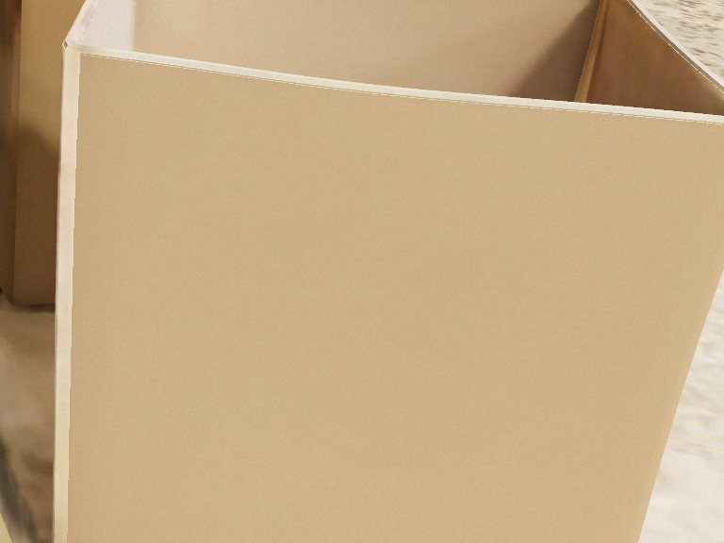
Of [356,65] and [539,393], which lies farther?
[356,65]

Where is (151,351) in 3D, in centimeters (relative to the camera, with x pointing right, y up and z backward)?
(-3.4, -1.3, -21.0)

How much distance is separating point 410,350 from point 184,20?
117mm

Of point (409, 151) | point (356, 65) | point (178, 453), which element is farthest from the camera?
point (356, 65)

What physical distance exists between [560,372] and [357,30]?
0.371ft

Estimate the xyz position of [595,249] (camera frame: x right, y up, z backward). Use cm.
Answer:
(3.7, 0.4, -20.5)

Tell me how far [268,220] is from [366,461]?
0.157 feet

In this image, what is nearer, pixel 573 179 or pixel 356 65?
pixel 573 179

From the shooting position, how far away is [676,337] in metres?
0.213

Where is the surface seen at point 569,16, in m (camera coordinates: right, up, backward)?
(0.047, 0.058, -0.296)

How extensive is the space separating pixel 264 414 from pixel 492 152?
59mm

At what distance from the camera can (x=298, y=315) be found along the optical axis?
20.9cm

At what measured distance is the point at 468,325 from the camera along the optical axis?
0.692 ft

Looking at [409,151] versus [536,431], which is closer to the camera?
[409,151]

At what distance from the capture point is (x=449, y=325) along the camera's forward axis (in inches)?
8.30

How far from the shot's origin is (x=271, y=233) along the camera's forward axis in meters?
0.202

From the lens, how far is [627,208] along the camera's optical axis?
7.96 inches

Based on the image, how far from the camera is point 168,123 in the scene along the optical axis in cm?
19.4

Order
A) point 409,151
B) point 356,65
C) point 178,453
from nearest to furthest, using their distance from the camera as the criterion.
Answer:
point 409,151, point 178,453, point 356,65

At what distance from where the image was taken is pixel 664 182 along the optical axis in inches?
7.89

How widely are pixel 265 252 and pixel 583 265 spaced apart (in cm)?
5.1

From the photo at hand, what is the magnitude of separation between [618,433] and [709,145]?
5.3 centimetres

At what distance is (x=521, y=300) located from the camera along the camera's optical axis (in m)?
0.209
